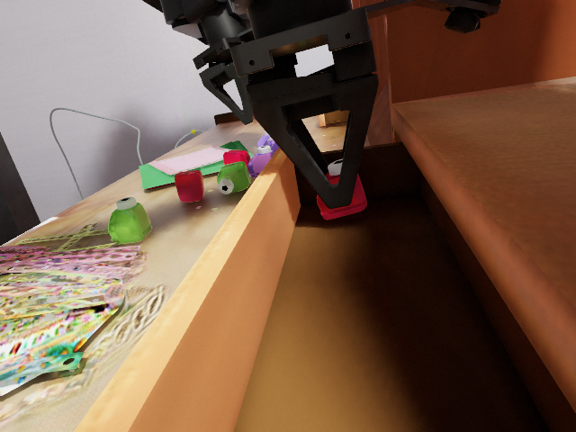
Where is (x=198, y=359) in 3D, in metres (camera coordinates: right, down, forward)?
(-0.024, 0.039, 0.102)

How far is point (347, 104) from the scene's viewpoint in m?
0.193

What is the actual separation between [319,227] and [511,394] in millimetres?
154

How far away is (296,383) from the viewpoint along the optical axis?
0.438 feet

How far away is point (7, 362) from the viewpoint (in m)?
0.172

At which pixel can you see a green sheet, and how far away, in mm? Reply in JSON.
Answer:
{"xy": [147, 172], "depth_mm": 526}

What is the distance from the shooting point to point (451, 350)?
0.136m

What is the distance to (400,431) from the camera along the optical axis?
111mm

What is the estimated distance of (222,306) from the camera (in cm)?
12.2

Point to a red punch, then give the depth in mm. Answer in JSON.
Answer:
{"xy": [356, 207], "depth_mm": 236}

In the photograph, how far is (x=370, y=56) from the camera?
182 millimetres

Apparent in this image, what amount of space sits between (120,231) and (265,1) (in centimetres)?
20.9

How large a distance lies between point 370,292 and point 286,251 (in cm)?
6.8

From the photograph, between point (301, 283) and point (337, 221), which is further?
point (337, 221)

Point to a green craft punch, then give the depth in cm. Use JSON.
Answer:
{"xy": [229, 176], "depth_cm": 38.1}

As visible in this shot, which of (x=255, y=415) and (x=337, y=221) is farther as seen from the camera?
(x=337, y=221)

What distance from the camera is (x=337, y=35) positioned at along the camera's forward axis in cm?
16.6

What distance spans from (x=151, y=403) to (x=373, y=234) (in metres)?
0.175

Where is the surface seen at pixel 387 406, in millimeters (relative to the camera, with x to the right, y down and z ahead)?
(32, 60, 119)
